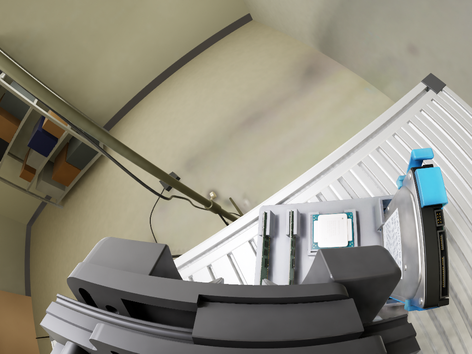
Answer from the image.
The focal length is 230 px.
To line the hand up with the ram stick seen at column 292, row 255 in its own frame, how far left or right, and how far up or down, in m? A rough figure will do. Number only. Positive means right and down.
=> (0.06, 0.06)
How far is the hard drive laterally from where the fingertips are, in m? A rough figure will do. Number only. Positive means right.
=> 0.13
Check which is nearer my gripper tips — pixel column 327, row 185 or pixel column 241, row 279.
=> pixel column 241, row 279
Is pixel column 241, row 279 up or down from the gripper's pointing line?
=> down
